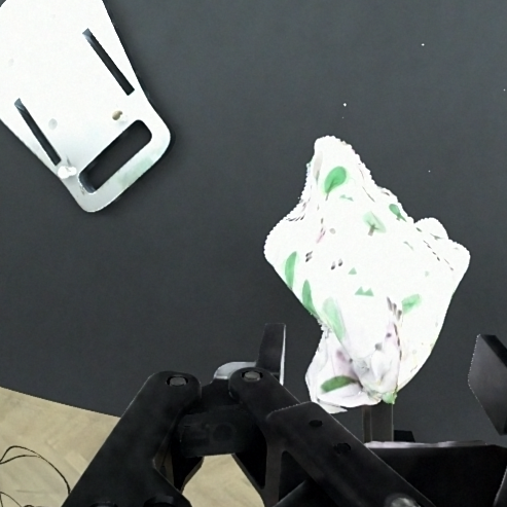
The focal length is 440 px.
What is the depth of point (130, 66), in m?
0.395
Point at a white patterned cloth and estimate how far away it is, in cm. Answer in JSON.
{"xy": [338, 225], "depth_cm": 19.0}
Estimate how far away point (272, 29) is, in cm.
40.4
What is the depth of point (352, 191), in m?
0.204
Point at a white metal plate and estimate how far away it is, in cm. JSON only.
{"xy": [80, 81], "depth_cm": 39.8}
